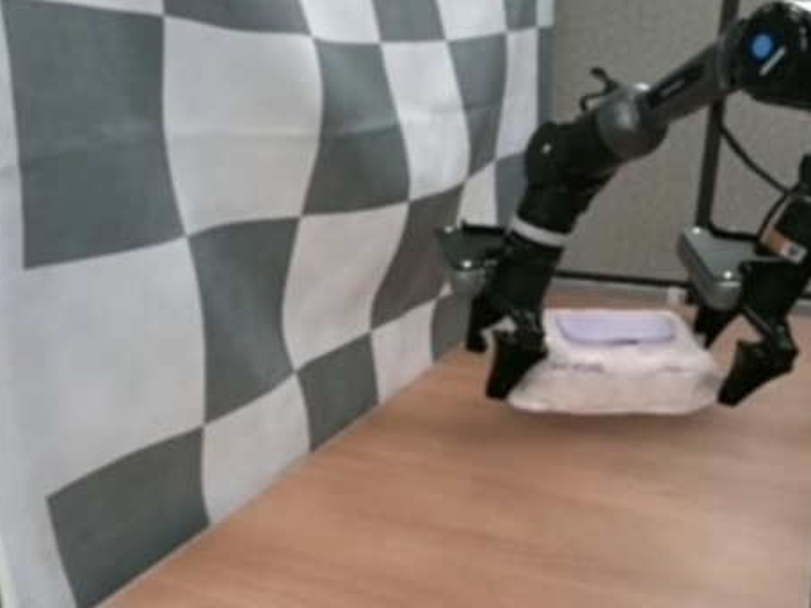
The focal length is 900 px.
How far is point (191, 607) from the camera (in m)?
0.66
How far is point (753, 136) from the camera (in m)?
1.27
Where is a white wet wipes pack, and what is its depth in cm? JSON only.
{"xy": [646, 365], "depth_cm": 87.1}
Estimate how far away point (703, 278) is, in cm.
84.0
